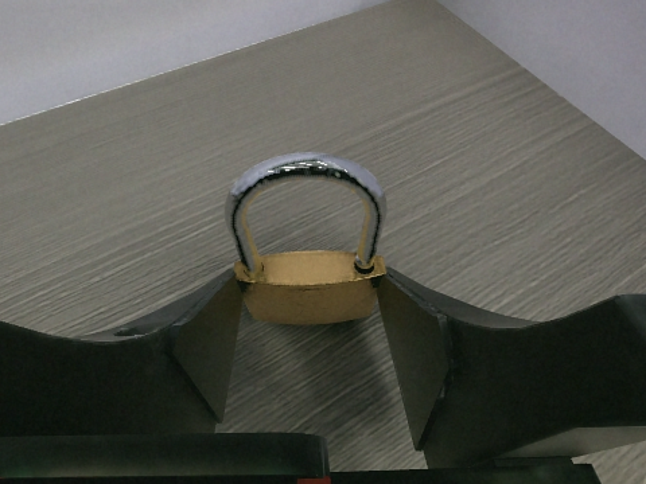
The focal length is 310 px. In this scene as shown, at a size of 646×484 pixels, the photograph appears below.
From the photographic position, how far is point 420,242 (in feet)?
0.67

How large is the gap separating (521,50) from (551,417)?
389 millimetres

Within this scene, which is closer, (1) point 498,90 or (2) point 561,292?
(2) point 561,292

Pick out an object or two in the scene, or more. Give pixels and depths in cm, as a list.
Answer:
- brass padlock [308,303]: 14.7 cm

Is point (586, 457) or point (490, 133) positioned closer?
point (586, 457)

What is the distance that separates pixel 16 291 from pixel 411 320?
22.2cm

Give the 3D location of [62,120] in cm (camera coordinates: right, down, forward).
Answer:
(-20.8, -9.7, 23.5)

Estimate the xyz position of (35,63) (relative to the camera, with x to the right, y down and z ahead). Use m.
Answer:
(-0.243, -0.150, 0.248)

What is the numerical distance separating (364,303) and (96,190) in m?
0.20

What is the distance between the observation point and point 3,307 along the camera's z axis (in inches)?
6.66

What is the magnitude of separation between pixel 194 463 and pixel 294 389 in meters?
0.15

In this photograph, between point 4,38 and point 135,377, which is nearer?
point 135,377

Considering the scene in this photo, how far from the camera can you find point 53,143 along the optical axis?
224 mm

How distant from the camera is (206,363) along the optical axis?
3.79 inches

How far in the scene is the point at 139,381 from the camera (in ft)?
0.20

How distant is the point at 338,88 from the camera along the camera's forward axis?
10.43 inches

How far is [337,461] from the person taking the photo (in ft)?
0.48

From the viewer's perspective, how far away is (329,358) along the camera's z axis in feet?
0.55
